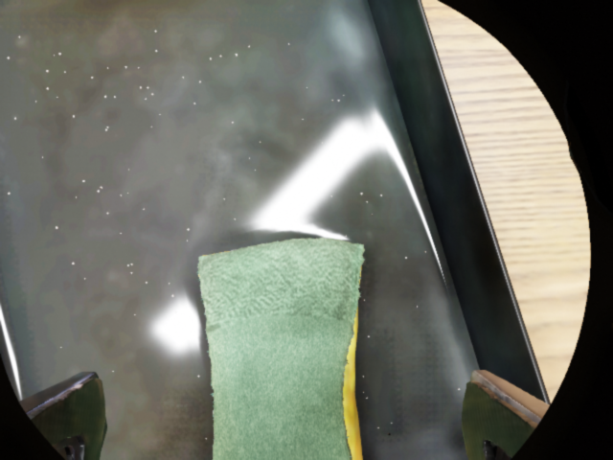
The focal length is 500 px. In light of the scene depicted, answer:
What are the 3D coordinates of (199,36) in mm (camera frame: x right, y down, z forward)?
(-43, -78, 203)

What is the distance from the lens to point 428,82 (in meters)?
0.170

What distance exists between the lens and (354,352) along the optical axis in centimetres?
18.3

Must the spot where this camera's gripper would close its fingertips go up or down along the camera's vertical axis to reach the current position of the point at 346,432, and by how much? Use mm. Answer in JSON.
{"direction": "down", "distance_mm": 30}

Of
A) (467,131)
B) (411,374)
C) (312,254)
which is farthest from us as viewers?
(467,131)

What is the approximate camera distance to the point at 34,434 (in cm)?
1.5

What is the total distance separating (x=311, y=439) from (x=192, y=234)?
0.086 metres

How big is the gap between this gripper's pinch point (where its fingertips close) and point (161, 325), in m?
0.095

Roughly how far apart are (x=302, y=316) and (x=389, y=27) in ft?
0.367

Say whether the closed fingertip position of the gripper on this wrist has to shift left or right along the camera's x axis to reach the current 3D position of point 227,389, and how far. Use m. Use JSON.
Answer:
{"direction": "left", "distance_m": 0.021}

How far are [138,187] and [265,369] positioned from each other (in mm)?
86

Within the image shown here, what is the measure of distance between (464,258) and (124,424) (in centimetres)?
13.6

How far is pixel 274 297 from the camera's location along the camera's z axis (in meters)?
0.167

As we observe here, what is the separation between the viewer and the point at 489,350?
174 millimetres

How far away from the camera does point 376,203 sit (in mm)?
194

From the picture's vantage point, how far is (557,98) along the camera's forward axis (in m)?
0.016

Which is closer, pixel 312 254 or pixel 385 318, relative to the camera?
pixel 312 254

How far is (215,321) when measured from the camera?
17.0cm

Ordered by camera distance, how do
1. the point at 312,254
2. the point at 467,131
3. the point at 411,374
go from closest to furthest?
the point at 312,254
the point at 411,374
the point at 467,131

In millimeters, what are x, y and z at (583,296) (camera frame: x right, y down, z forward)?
(108, 26, 197)

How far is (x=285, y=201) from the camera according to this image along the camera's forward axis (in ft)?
0.638

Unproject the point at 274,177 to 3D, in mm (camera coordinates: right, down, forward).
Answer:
(-12, -20, 196)

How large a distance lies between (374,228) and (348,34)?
0.261ft

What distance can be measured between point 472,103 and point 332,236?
0.267 feet

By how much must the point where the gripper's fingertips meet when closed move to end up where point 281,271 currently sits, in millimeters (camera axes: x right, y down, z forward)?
(-3, -22, 58)

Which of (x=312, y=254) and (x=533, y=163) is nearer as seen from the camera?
(x=312, y=254)

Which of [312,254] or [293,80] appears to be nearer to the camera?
[312,254]
